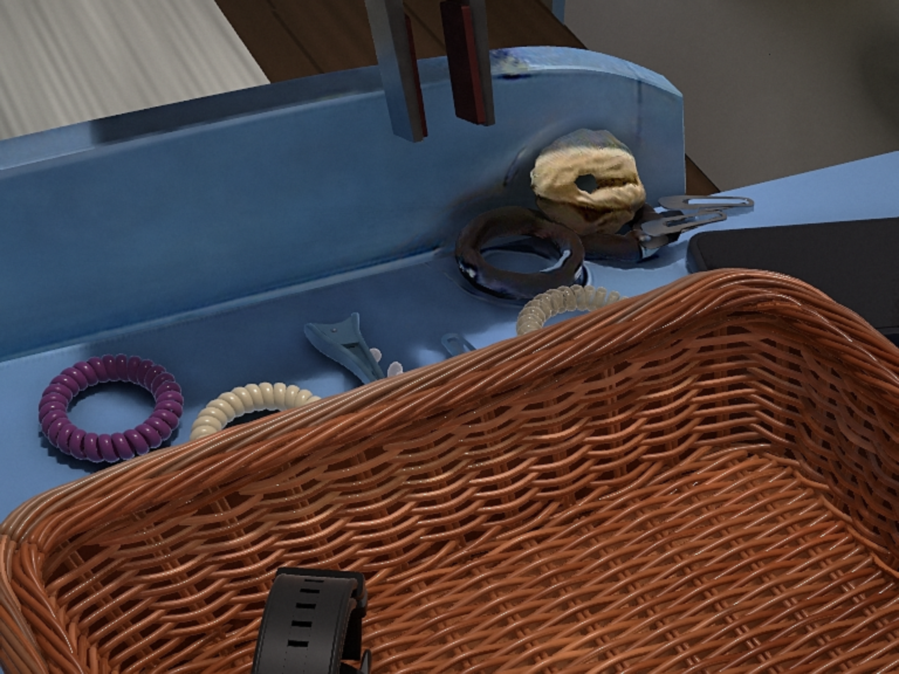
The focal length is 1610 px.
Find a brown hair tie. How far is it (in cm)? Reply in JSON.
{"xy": [496, 221], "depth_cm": 67.9}
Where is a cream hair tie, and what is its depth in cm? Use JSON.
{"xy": [578, 207], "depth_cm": 66.9}
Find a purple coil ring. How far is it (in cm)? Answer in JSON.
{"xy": [112, 370], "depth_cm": 60.7}
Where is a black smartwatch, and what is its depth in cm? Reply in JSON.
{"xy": [307, 621], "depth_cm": 43.2}
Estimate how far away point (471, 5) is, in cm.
56.2
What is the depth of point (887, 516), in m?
0.529
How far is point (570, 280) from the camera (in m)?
0.656
